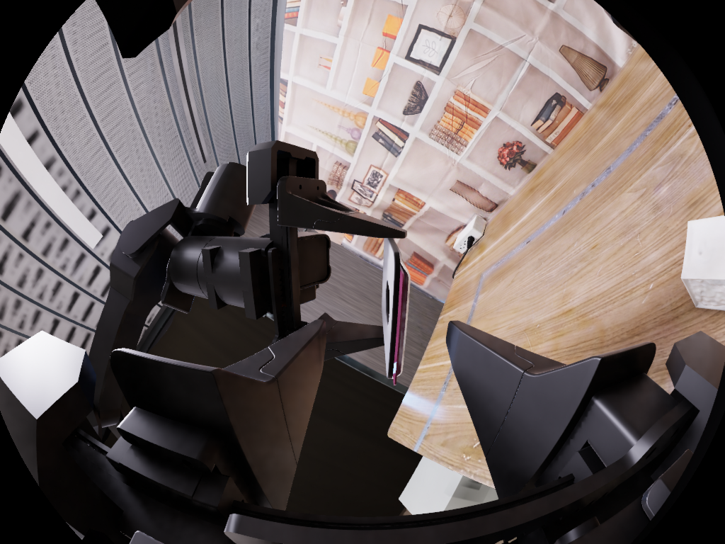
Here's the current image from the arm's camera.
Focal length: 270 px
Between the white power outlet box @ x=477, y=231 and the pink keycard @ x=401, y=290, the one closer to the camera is the pink keycard.
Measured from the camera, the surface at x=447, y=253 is 1023 millimeters away.
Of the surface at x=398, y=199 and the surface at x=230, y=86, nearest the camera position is the surface at x=398, y=199.
